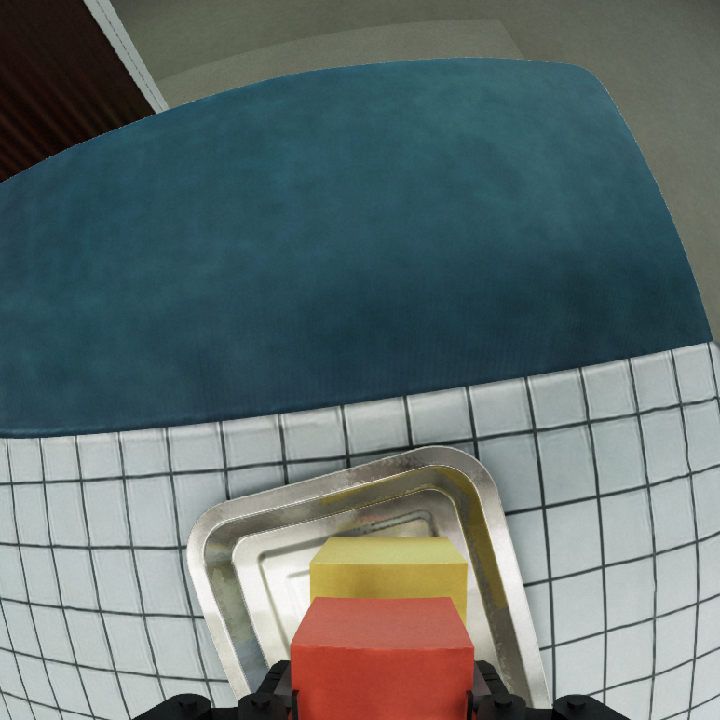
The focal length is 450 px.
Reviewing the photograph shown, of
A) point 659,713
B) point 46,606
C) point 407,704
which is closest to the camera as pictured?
point 407,704

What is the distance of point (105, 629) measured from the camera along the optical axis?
24.1 centimetres

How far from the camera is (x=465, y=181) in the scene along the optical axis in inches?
11.72

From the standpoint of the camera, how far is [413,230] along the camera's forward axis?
0.291 meters

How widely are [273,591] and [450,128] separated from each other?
34.5 centimetres

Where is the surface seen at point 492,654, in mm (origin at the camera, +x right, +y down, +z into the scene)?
(79, 178, 223)

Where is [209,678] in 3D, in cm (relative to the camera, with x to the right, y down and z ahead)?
(-10.3, 20.5, 23.1)

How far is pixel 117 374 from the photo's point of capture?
0.925ft

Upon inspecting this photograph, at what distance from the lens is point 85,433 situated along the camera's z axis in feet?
0.900

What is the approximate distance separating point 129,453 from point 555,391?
0.277 m

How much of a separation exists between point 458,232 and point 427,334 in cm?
7.6

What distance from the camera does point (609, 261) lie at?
0.914 feet

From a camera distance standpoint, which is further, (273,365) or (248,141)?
(248,141)

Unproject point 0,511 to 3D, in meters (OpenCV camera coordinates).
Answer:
(-0.287, 0.112, 0.262)

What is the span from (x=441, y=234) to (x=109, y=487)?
28.1cm

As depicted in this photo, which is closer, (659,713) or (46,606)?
(659,713)

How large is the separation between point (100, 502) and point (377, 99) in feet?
1.189

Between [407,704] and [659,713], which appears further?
[659,713]

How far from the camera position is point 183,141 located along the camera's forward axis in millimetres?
324

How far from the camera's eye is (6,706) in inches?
8.81

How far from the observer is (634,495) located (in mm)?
240

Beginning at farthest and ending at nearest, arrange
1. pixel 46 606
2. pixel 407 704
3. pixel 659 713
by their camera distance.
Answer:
pixel 46 606, pixel 659 713, pixel 407 704

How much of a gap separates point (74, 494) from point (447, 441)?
10.14 inches
